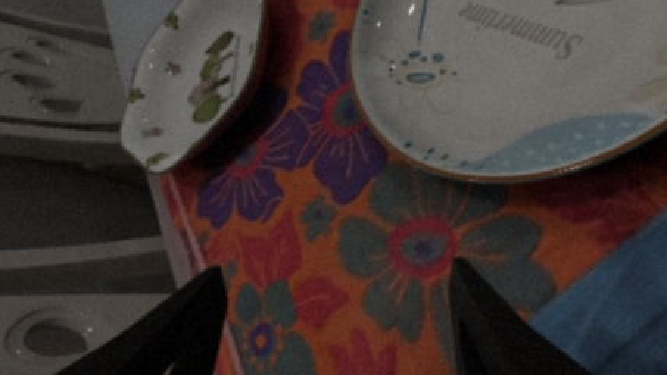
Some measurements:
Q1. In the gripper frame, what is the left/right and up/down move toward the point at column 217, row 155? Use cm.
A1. Left 12.0 cm and down 9.8 cm.

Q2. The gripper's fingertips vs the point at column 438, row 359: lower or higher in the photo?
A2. Higher.

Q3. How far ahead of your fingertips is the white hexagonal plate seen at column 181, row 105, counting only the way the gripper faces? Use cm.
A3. 30.4 cm.

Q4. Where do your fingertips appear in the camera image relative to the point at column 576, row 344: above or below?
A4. Above.

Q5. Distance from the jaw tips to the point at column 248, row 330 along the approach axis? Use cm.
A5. 10.2 cm.

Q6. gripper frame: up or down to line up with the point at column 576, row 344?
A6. Down.

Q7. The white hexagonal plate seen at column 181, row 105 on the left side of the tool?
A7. Yes.

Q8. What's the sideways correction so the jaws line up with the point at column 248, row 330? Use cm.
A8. Left 7.0 cm.

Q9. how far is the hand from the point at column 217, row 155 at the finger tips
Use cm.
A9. 27.9 cm.

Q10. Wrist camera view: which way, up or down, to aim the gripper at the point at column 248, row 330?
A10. Down.

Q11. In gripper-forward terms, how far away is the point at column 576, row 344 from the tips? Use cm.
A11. 3.0 cm.

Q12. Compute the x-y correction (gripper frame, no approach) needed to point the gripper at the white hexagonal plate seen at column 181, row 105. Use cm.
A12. Left 17.4 cm and down 8.4 cm.

